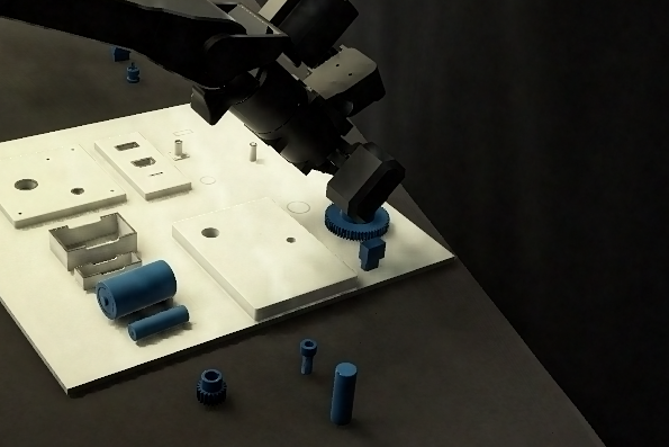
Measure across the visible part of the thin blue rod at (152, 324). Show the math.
Physical size ≈ 5.2 cm
Edges: (129, 333), (188, 312)
Apparent size = sqrt((188 - 129)^2 + (333 - 312)^2) = 63 px
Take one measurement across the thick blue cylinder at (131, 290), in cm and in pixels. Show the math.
Physical size ≈ 6.5 cm
Edges: (99, 303), (174, 275)
Apparent size = sqrt((174 - 99)^2 + (303 - 275)^2) = 80 px
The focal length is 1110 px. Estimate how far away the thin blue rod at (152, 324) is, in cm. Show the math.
Depth = focal length * physical size / apparent size = 1110 * 5.2 / 63 = 91.6 cm
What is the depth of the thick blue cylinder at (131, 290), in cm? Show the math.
Depth = focal length * physical size / apparent size = 1110 * 6.5 / 80 = 90.2 cm
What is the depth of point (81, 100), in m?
1.237
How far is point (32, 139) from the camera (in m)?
1.140
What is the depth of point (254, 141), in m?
1.187
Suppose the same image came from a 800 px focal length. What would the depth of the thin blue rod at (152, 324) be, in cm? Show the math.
Depth = focal length * physical size / apparent size = 800 * 5.2 / 63 = 66.0 cm
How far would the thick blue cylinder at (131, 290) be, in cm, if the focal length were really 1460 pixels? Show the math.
Depth = focal length * physical size / apparent size = 1460 * 6.5 / 80 = 118.6 cm
